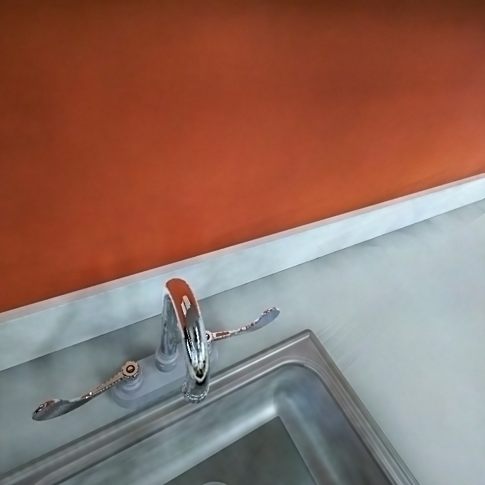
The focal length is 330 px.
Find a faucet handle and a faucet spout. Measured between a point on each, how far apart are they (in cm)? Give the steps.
Faucet handle: pixel (40, 415), depth ≈ 33.0 cm
Faucet spout: pixel (180, 300), depth ≈ 28.1 cm
Offset in the image plane ≈ 19.2 cm
Depth offset = 33.0 - 28.1 = 4.9 cm
Total distance = sqrt(offset in the image plane^2 + depth offset^2) = sqrt(19.2^2 + 4.9^2) = 19.8 cm
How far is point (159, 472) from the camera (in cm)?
48.3
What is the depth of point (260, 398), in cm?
56.4
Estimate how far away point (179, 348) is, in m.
0.479
